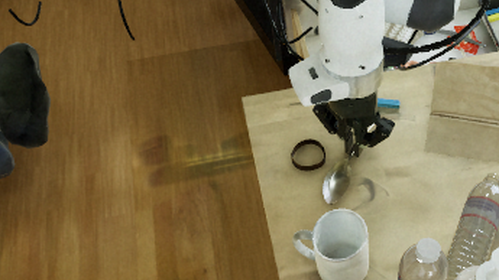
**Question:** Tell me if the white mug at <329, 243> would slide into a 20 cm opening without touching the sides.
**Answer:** Yes

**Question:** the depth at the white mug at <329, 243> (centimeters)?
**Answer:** 98.4

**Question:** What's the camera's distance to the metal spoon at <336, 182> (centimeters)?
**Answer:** 107.6

